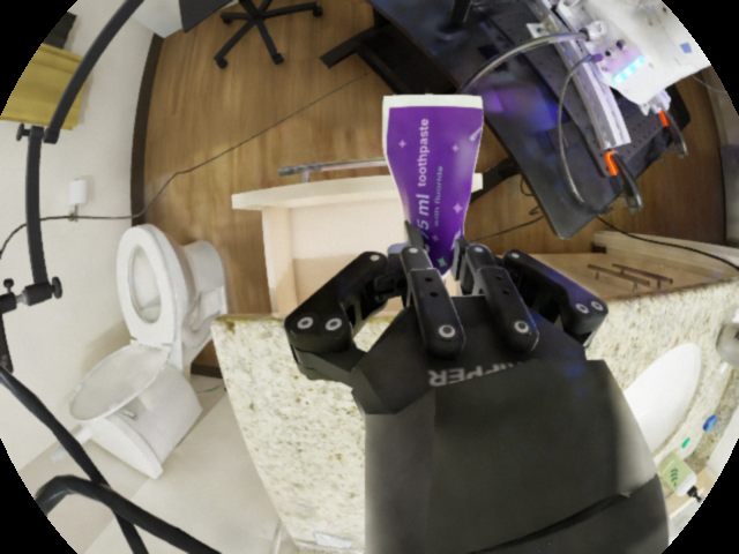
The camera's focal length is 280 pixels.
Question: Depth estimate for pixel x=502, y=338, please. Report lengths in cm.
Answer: 8.0 centimetres.

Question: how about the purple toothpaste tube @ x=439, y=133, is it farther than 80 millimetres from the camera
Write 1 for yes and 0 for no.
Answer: 1

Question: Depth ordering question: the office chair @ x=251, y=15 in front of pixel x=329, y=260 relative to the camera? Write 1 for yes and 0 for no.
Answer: 0

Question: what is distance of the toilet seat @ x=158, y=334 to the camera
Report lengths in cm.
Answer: 78.8 centimetres.

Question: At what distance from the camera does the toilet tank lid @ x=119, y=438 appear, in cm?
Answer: 45.7 centimetres.

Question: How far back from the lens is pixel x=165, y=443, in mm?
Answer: 572 millimetres.

